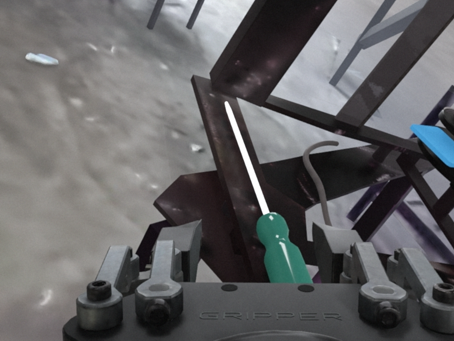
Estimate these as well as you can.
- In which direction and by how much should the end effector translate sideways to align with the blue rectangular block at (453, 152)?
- Looks like 7.1 in right.
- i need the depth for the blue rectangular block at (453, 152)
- Around 18.5 in.
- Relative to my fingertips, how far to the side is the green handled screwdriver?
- Should be 0.7 in right.
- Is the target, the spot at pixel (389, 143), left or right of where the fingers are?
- From what I can see, right.
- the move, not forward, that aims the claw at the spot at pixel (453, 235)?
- 7.4 in right and 3.2 in down, then it's aligned.
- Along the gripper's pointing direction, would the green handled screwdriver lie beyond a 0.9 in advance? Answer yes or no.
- Yes
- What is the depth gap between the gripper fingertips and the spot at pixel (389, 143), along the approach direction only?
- That'd be 12.5 in.
